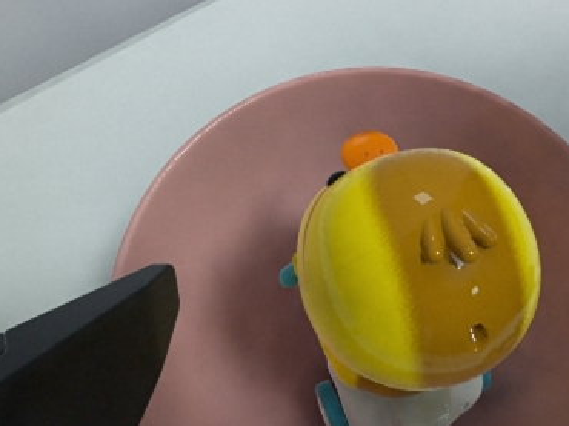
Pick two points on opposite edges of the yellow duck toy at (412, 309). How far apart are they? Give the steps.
Actual span ≈ 4.7 cm
Edge pixels: (298, 244), (501, 360)
Span in pixels = √((501 − 298)² + (360 − 244)²) = 234 px
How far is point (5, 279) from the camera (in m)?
0.221
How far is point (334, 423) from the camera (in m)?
0.167
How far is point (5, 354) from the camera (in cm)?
6.6
